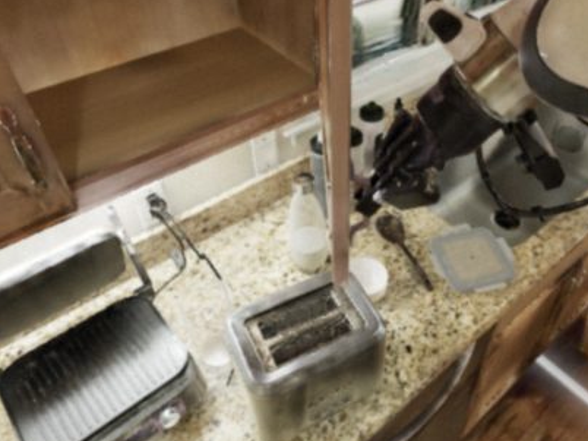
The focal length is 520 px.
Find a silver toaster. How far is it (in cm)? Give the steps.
Position in the image: (313, 384)
Opposite edges: (238, 384), (384, 322)
Apparent span = √((384 - 238)² + (384 - 322)²) = 159 px
Physical span ≈ 26.2 cm
Depth = focal length × physical span / apparent span = 520 × 26.2 / 159 = 85.7 cm
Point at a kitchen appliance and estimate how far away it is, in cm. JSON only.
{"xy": [49, 396], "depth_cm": 91.3}
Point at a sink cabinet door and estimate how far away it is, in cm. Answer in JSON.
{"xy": [537, 323], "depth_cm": 166.4}
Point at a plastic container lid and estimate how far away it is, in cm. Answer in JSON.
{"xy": [470, 277], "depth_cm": 123.5}
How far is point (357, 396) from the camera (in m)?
0.980
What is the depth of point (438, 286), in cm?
122.6
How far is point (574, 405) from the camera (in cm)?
195.6
